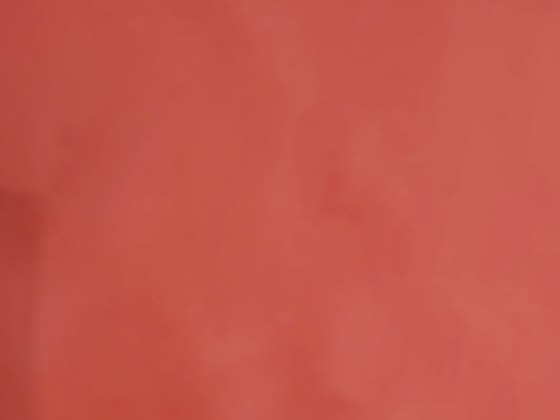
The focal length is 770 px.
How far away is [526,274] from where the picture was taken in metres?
0.263

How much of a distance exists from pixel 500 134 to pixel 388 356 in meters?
0.087

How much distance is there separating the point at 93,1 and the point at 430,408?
0.610ft

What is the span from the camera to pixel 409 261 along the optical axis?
265 millimetres

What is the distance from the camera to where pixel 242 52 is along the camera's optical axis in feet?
0.901

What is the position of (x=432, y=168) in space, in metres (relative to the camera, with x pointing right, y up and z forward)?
(0.053, 0.015, 0.268)

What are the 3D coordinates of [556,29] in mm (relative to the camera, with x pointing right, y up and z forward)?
(98, 64, 270)

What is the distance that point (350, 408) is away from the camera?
262mm

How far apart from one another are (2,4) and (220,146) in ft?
0.309

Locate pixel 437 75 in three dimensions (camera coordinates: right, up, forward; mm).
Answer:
(56, 48, 271)

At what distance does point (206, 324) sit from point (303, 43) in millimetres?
105

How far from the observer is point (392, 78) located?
0.890 feet

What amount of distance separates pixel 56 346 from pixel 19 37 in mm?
111

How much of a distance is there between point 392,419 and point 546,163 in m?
0.104

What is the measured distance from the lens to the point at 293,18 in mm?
275

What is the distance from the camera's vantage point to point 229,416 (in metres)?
0.264

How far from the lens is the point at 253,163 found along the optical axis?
27.1cm

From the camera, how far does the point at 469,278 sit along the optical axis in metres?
0.264
